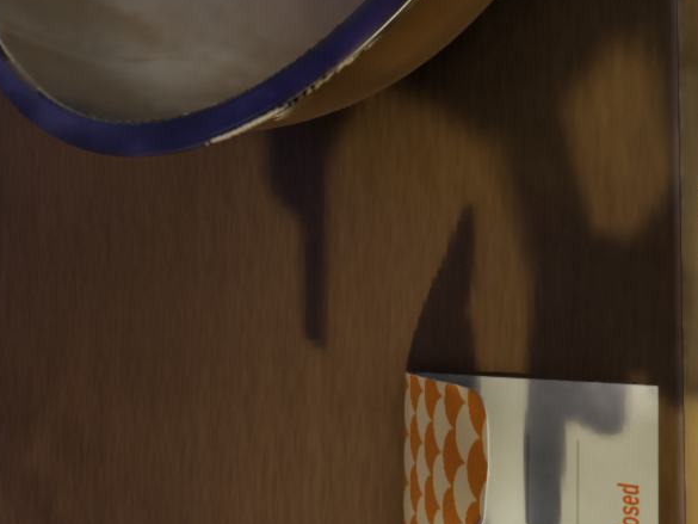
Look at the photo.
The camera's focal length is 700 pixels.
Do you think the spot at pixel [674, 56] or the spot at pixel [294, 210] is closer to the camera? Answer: spot at pixel [674, 56]
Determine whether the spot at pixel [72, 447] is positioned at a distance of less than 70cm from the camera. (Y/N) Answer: Y.
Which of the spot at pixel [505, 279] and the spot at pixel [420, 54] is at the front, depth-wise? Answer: spot at pixel [420, 54]
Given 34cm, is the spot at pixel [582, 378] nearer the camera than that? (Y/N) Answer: Y.
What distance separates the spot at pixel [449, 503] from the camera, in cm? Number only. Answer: 15.8
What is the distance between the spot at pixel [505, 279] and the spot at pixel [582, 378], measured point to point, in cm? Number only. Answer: 3.2
